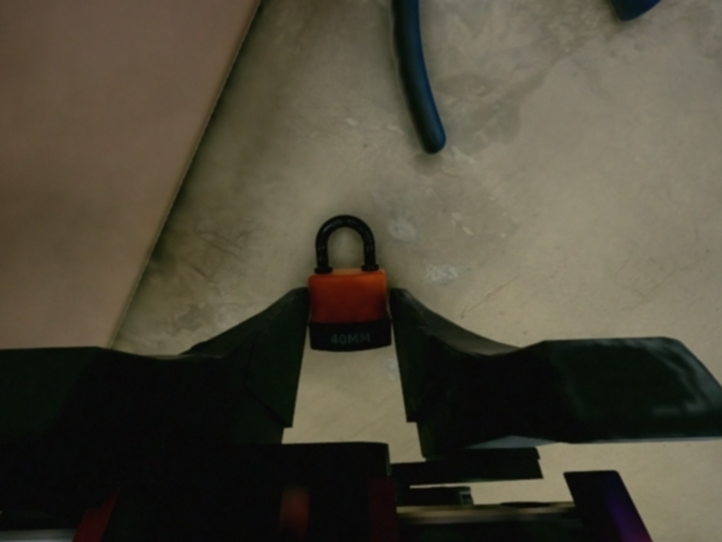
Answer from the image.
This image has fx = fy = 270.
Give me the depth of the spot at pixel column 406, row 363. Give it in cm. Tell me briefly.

About 11.5 centimeters.

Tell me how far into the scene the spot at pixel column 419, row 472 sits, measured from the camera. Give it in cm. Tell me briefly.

About 6.8 centimeters from the camera.

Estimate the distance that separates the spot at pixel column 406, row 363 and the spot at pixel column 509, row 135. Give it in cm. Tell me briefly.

Close to 12.6 centimeters.

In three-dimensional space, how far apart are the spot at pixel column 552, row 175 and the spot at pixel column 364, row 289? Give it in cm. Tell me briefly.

My estimate is 11.9 centimeters.

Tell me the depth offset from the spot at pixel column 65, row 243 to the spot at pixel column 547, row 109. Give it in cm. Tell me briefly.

About 4.7 centimeters.

